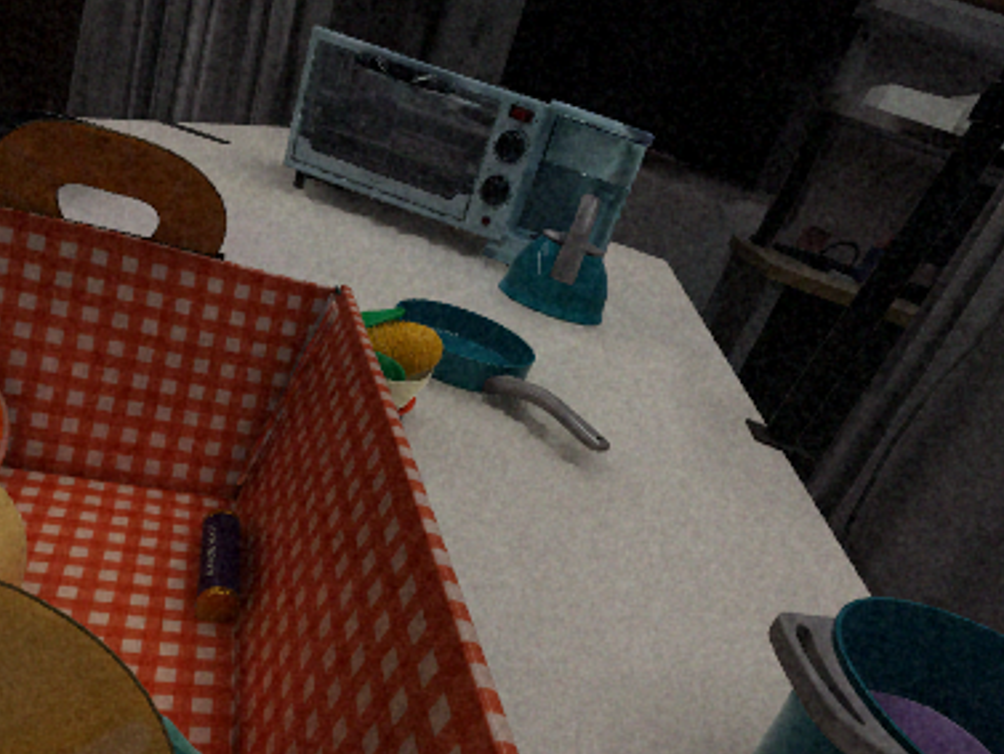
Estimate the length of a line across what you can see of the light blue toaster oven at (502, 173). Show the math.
Real size ≈ 45.8 cm
Edge pixels: (295, 108), (620, 211)
Apparent size = √((620 − 295)² + (211 − 108)²) = 341 px
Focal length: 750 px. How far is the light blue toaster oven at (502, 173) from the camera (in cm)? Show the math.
Distance from the camera = focal length × real size / apparent size = 750 × 45.8 / 341 = 100.7 cm
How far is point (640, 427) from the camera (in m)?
0.581
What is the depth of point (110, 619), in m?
0.231
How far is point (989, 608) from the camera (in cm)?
109.1
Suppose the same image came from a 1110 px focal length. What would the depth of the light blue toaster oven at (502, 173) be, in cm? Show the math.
Distance from the camera = focal length × real size / apparent size = 1110 × 45.8 / 341 = 149.1 cm
